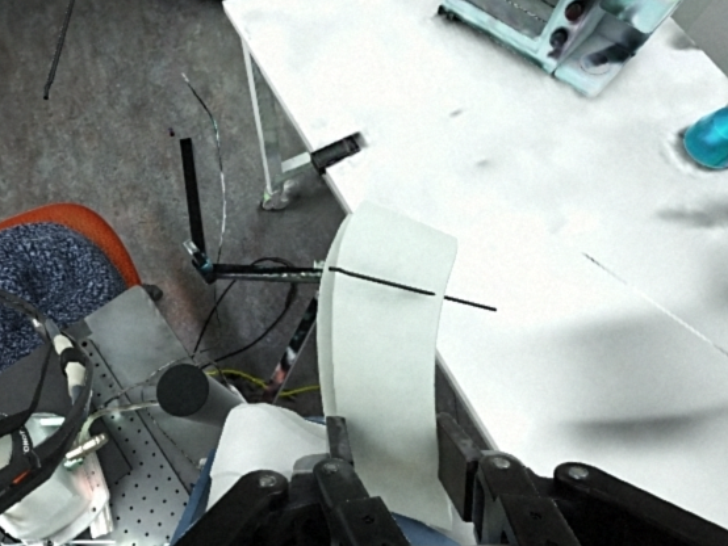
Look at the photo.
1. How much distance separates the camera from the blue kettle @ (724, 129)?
97.5 cm
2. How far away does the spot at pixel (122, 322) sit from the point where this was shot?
74.9 cm
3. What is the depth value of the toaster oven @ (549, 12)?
108.8 cm
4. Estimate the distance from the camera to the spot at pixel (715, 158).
99.7 cm
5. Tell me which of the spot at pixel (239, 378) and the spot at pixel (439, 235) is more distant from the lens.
The spot at pixel (239, 378)
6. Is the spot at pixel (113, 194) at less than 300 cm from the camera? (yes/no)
Yes
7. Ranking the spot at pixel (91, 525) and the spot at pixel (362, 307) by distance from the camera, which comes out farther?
The spot at pixel (91, 525)
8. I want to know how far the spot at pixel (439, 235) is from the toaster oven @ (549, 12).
111.0 cm
